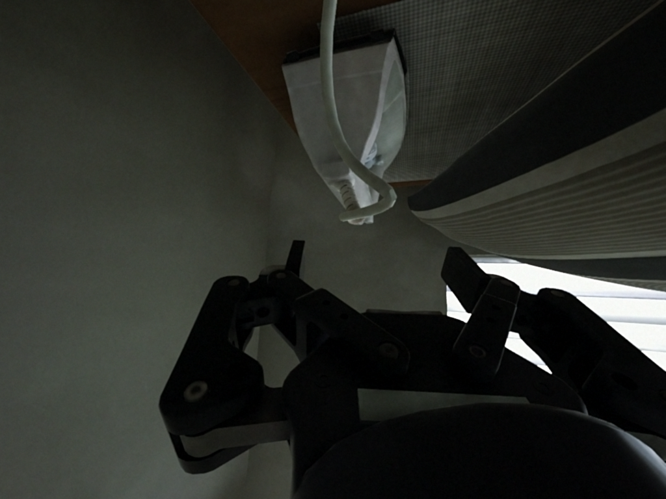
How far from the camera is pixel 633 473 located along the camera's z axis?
3.4 cm

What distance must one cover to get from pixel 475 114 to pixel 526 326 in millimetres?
300

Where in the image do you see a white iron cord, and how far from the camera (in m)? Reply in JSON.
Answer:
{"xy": [372, 209], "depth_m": 0.146}

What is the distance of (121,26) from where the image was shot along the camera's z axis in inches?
15.18

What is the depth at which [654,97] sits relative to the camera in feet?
0.45

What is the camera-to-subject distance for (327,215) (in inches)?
27.08

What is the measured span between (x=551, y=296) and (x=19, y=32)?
20.96 inches

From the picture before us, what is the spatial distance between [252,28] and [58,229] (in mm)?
319

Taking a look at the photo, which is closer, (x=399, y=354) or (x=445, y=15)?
(x=399, y=354)

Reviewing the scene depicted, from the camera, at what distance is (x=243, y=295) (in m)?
0.10

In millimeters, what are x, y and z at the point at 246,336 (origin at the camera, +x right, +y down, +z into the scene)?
(-36, 37, 111)

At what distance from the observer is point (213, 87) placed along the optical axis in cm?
55.6

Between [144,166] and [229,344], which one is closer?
[229,344]

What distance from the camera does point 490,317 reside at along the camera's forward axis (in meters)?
0.09

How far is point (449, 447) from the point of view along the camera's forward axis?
0.04 m

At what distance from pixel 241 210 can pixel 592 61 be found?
2.001 feet

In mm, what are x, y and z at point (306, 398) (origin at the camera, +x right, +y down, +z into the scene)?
(-7, 37, 66)

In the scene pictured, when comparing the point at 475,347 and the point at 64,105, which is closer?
the point at 475,347
